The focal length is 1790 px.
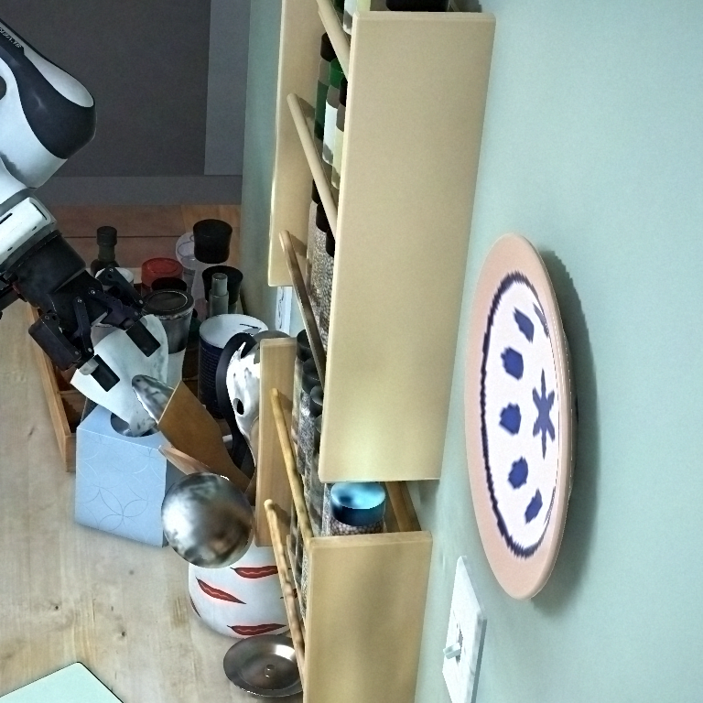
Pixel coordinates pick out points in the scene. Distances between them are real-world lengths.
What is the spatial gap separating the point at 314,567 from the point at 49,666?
578 millimetres

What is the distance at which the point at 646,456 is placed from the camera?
90.4 centimetres

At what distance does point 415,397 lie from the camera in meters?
1.32

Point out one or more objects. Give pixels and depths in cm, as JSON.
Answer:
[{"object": "steel ladle", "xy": [200, 502], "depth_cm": 170.9}]

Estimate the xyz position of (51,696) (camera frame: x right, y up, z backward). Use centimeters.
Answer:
(-30.4, -35.0, -181.4)

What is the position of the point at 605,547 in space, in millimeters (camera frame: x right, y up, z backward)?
(138, -107, -973)

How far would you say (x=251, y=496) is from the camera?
189.1cm

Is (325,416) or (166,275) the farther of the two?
(166,275)

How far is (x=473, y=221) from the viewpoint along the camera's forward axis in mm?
1247

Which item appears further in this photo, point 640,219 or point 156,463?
point 156,463

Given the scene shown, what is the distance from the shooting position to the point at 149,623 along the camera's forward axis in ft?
6.35

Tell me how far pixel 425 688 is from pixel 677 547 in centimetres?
60.6

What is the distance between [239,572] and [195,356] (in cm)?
45.2

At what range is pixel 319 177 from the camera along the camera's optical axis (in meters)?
1.38

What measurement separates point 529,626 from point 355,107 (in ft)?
1.18

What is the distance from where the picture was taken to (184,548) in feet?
5.57

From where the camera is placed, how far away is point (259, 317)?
7.971ft

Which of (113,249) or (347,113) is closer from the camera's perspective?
(347,113)
